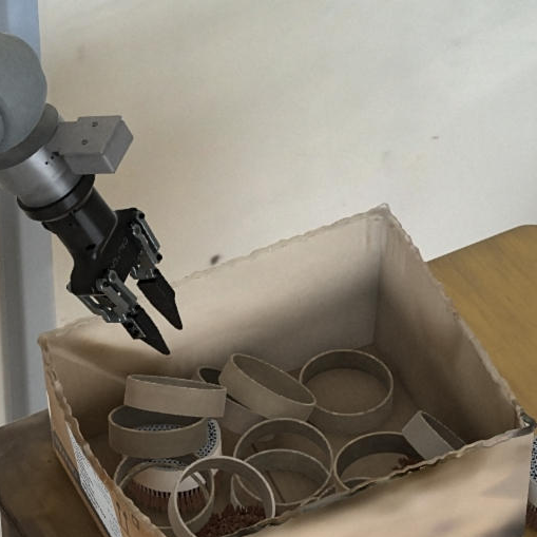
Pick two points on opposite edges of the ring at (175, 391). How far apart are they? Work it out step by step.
Real size ≈ 8.9 cm
Opposite edges: (125, 390), (224, 402)
Apparent size = sqrt((224 - 125)^2 + (402 - 390)^2) = 100 px
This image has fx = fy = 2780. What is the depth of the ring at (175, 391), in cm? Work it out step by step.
Depth = focal length * real size / apparent size = 2780 * 8.9 / 100 = 247.4 cm
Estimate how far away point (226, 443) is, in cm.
258.2
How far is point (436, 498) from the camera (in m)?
2.36
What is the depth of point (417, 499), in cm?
234.7
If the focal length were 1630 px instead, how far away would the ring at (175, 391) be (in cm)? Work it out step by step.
Depth = focal length * real size / apparent size = 1630 * 8.9 / 100 = 145.1 cm
